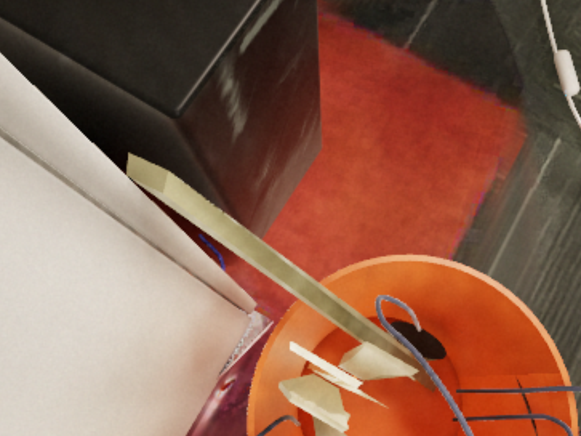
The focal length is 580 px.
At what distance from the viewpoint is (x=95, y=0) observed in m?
0.50

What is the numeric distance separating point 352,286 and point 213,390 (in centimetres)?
38.1

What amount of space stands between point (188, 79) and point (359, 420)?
0.60 meters

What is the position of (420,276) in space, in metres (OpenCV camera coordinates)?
(0.139, 0.063, 0.615)

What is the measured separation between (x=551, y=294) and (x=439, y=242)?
196 millimetres

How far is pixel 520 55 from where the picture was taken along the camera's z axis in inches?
40.10

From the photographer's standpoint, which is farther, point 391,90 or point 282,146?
point 391,90

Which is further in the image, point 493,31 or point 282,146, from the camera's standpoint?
point 493,31

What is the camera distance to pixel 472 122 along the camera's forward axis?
3.251 ft

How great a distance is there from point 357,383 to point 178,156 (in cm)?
36.2

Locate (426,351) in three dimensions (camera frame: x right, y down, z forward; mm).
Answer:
(189, 186, 795)

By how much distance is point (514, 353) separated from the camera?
24.22 inches

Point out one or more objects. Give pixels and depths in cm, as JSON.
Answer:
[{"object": "slat", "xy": [343, 314], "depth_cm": 54.2}]

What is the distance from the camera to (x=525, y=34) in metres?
1.03

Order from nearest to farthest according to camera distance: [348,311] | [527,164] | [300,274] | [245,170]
[300,274], [348,311], [245,170], [527,164]

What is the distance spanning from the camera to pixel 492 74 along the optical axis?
1.01 meters

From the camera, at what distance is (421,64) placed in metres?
1.03

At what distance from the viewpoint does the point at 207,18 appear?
0.49 metres
